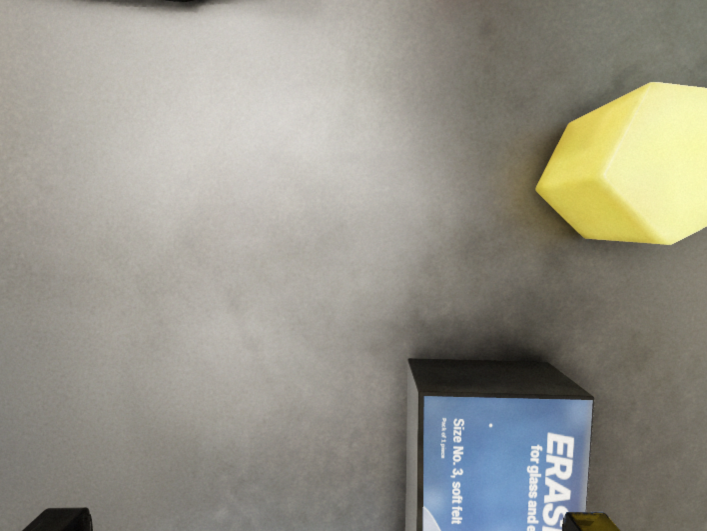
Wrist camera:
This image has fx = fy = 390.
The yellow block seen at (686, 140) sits 3.7 inches from the camera.
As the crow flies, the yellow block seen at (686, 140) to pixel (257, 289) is 5.3 inches.
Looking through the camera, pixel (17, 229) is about 5.7 inches away.
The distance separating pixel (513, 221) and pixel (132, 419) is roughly 6.4 inches.
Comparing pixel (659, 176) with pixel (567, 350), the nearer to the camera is pixel (659, 176).
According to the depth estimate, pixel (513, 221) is 5.4 inches from the camera.
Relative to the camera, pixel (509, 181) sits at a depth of 5.4 inches.
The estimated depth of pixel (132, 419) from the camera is 6.0 inches.
